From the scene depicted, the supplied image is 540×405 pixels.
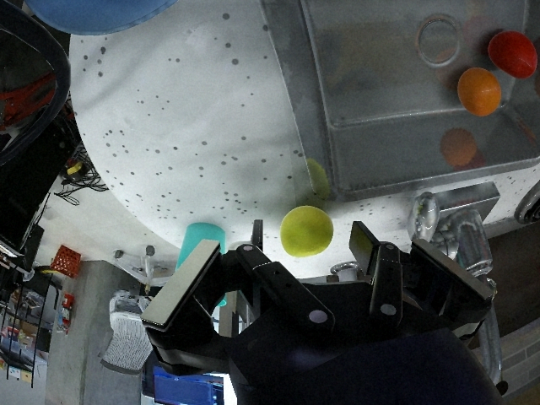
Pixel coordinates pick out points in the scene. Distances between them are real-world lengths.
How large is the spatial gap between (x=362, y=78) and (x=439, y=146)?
0.086 meters

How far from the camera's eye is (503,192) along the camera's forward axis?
17.4 centimetres

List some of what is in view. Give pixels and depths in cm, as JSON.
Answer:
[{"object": "red fruit", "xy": [501, 59], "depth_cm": 10.2}, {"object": "yellow lemon", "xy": [304, 236], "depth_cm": 15.7}, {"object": "orange ball", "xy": [480, 83], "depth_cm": 12.3}]

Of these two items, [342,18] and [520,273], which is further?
[520,273]

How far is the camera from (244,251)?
0.379 ft

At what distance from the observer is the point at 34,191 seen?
525 mm

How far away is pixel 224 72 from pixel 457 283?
14.7 cm

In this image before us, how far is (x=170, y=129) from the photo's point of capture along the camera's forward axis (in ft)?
0.420

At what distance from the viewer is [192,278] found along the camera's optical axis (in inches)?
3.44

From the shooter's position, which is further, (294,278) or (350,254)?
(350,254)

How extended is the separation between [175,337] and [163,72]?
113 millimetres

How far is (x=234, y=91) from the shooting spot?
0.111m

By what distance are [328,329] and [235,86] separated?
11.0cm

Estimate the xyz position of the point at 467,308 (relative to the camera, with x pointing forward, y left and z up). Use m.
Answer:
(0.069, -0.080, -0.043)

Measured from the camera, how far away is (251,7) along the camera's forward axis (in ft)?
0.252

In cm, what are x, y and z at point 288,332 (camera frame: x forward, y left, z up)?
(7.2, -0.6, -4.2)

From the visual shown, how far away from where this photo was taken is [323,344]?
2.59 inches

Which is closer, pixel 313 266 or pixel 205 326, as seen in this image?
pixel 205 326
